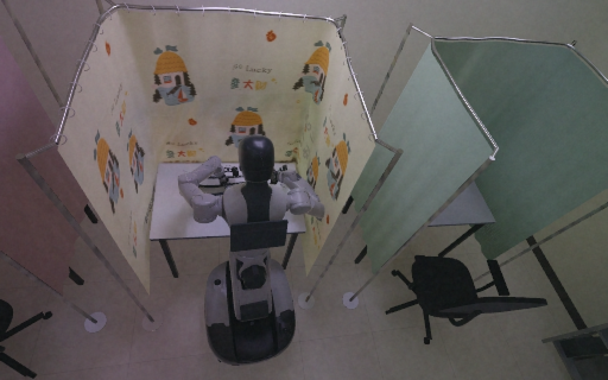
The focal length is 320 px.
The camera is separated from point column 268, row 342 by 224 centimetres.
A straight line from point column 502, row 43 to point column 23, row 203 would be 278 centimetres long.
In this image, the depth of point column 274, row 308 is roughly 225 centimetres.
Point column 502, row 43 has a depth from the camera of 194 centimetres.
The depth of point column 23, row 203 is 162 centimetres.
